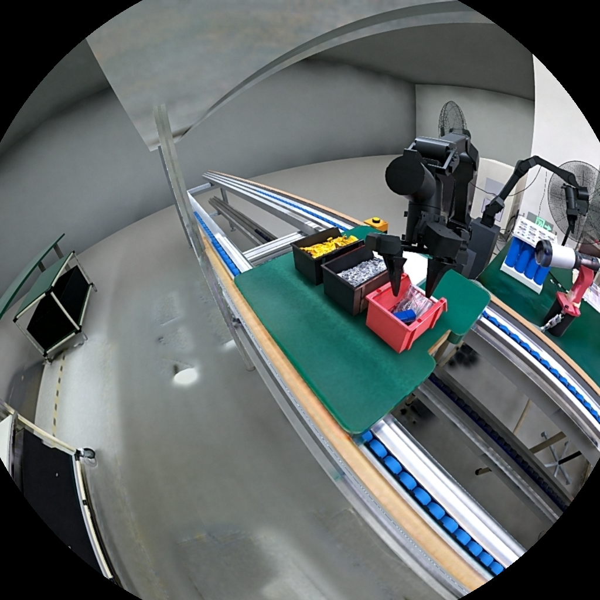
[request] What's the depth to the red bin at x=383, y=297, in cm? Format: JSON
[reply] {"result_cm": 42}
[request] Out of point x=363, y=228 and the green conveyor pallet at x=353, y=386, which one is the farther away? Format: JSON
[reply] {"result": "point x=363, y=228"}
[request] From point x=350, y=292, how far is the red bin at x=383, y=297, in cm? Format: JSON
[reply] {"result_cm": 6}
[request] What is the depth value of point x=497, y=266, in cm? Format: JSON
[reply] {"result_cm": 61}
[request] Point x=363, y=228 and the green conveyor pallet at x=353, y=386: distance, in cm? Format: JSON
[reply] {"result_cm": 57}
[request] If I drew a straight line from point x=346, y=361 to point x=435, y=502, how long would it be, in cm? Format: JSON
[reply] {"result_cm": 29}
